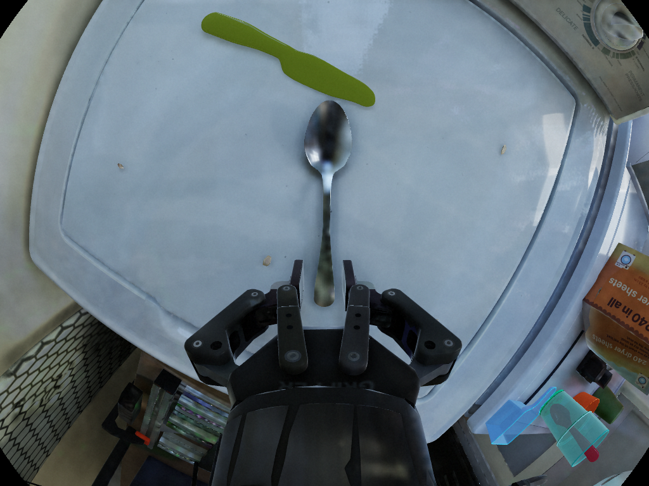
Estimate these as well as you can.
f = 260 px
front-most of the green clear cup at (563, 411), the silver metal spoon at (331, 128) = silver metal spoon
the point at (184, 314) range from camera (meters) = 0.236
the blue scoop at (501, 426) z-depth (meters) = 0.265
